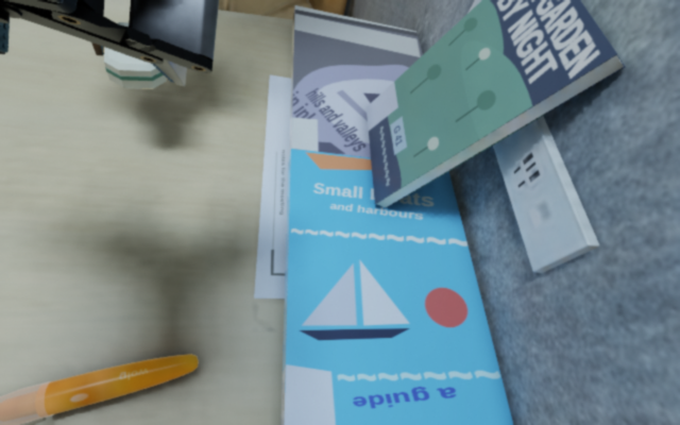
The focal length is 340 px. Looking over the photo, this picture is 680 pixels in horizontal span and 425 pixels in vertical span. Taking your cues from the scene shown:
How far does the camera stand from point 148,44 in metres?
0.127

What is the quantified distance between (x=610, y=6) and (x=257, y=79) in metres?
0.353

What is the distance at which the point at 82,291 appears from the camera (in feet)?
0.885

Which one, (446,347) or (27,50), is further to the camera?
(27,50)

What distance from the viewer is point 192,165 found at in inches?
13.74

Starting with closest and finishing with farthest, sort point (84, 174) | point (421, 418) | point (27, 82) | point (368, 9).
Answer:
point (421, 418) < point (84, 174) < point (27, 82) < point (368, 9)

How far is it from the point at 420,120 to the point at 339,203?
0.364ft

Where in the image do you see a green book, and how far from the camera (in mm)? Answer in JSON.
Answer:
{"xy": [564, 50], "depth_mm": 227}

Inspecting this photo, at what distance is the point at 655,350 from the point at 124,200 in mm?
400

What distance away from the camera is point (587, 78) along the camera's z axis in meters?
0.215

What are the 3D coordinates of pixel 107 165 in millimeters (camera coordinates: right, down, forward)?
(-224, -46, 327)

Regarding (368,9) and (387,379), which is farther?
(368,9)

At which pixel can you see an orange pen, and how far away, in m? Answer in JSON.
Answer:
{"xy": [63, 400], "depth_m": 0.219}

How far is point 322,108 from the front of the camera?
15.67 inches

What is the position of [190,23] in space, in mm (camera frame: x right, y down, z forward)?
(-62, -78, 141)

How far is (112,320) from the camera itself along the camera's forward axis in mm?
265

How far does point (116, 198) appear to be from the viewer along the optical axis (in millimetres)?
313

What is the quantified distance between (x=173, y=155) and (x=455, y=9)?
38.5 cm

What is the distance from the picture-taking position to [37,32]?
1.259 ft
